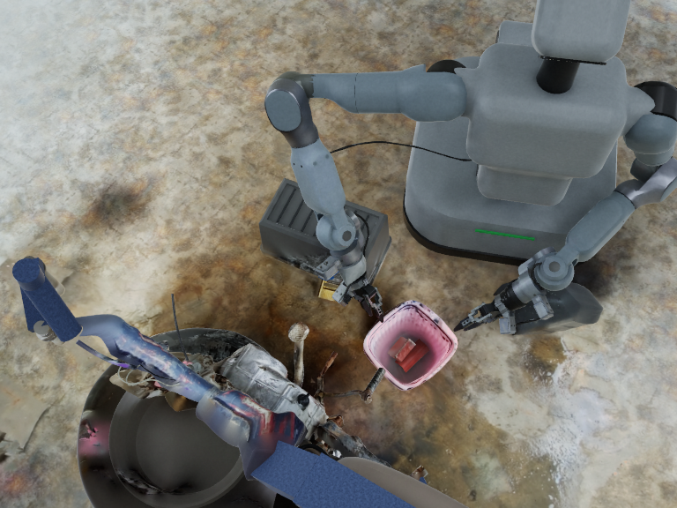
By my estimate, the motorcycle assembly at (x=232, y=415) is one hundred fifty centimetres from the camera.
Point (x=518, y=284) is more remote from the camera than point (x=589, y=78) by thirty-seven centimetres.
The difference in camera distance, point (x=450, y=139) minus point (x=262, y=358), is thirty-seven centimetres.
Point (x=625, y=126) lies at roughly one hundred forty-six centimetres from the camera.
The camera is separated from point (x=534, y=227) by one hundred ninety-two centimetres.
